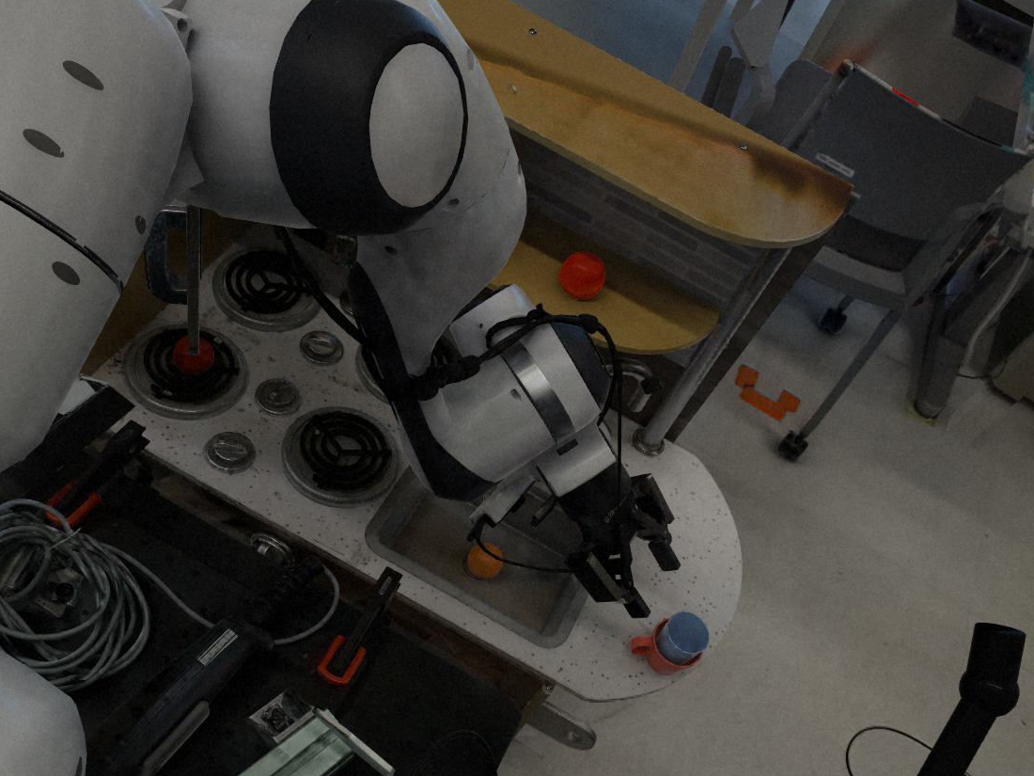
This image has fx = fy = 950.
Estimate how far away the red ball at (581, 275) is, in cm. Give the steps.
Real size: about 4.7 cm
Opposite edges: (574, 298), (589, 253)
Size in the image = sqrt((589 - 574)^2 + (298 - 253)^2) = 47 px
Distance = focal length * real size / size in the image = 950 * 4.7 / 47 = 95.0 cm
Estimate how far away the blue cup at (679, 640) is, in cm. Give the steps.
Real size: about 5.7 cm
Opposite edges: (663, 657), (701, 619)
Size in the image = sqrt((701 - 663)^2 + (657 - 619)^2) = 54 px
Distance = focal length * real size / size in the image = 950 * 5.7 / 54 = 100.3 cm
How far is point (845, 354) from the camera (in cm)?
232.1
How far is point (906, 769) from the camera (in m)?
1.74
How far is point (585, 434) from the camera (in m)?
0.86
